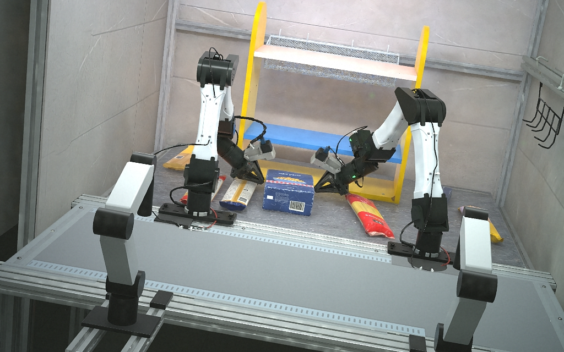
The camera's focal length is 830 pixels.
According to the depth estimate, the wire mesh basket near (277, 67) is 2.79 meters from the camera.
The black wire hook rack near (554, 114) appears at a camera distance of 2.20 meters.
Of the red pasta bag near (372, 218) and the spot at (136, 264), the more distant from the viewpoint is the red pasta bag near (372, 218).
